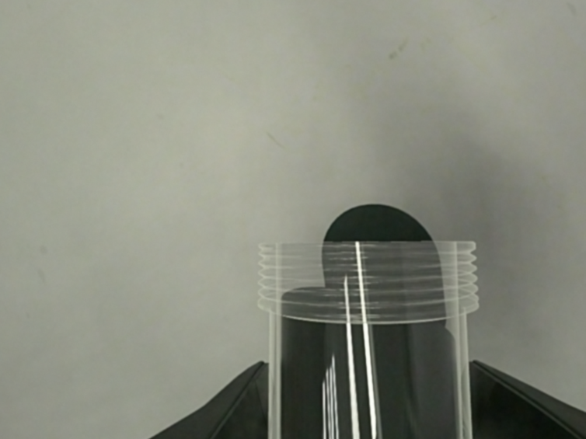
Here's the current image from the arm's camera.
the spot at pixel (560, 26) camera depth: 17.0cm.
the spot at pixel (546, 55) camera depth: 17.2cm.
the spot at pixel (573, 22) camera depth: 17.0cm.
the spot at pixel (163, 228) camera depth: 19.4cm.
the spot at pixel (579, 29) camera depth: 17.0cm.
the spot at pixel (352, 112) camera depth: 18.2cm.
the spot at pixel (207, 219) camera range: 19.2cm.
distance from the spot at pixel (207, 219) to the spot at pixel (579, 29): 19.3cm.
